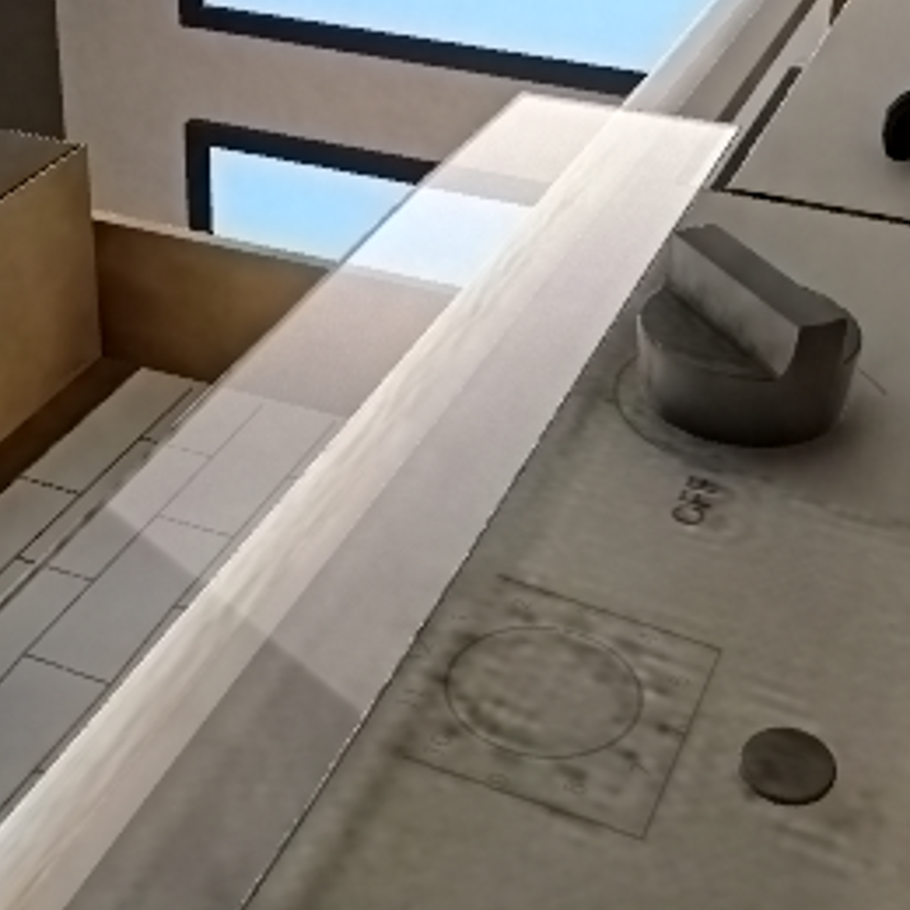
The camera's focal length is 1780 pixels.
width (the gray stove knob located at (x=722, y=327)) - 0.039 m
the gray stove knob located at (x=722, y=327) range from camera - 0.315 m
